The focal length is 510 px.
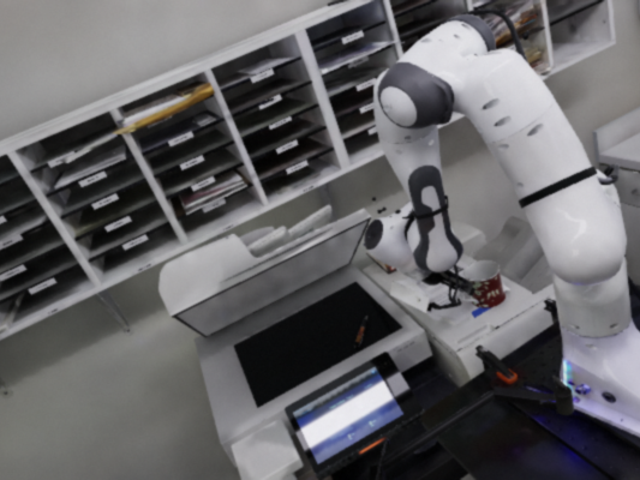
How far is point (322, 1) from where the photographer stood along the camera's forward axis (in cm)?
158.7

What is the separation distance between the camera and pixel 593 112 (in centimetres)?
210.5

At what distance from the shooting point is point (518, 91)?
0.688 metres

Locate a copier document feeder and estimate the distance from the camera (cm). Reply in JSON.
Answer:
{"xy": [257, 280], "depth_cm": 128.9}

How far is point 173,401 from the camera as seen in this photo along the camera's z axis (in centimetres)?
184.0

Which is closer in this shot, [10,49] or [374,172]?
[10,49]

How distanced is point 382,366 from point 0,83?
1.254m

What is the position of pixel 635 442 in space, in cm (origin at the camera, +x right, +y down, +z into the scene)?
(50.4, 32.3, 80.8)

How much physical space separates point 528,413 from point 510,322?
352 millimetres

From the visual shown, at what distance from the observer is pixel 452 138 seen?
190.6cm

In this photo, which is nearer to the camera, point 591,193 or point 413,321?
point 591,193

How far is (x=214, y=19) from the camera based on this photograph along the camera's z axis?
1495 mm

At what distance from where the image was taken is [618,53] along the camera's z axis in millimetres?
2056

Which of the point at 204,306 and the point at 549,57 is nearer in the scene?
the point at 204,306

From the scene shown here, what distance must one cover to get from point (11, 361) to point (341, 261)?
109.2cm

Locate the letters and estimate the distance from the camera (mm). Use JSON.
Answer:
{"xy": [138, 113], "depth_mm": 1206}

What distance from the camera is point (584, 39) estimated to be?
1728 mm

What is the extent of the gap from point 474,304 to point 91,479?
1491 millimetres

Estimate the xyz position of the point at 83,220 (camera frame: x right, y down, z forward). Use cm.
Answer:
(-66.2, -5.5, 141.5)
